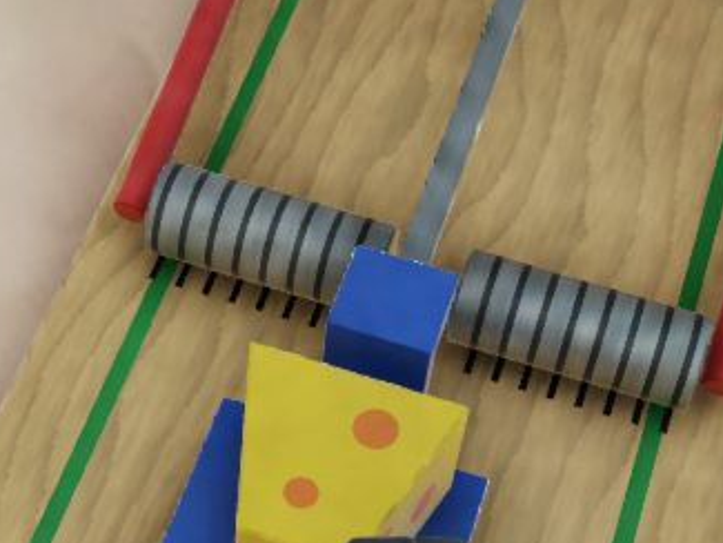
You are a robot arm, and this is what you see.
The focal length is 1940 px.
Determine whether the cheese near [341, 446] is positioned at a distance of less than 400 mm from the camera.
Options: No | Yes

Yes

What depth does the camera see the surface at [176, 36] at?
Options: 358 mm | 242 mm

242 mm

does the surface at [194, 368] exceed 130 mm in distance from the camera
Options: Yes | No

Yes

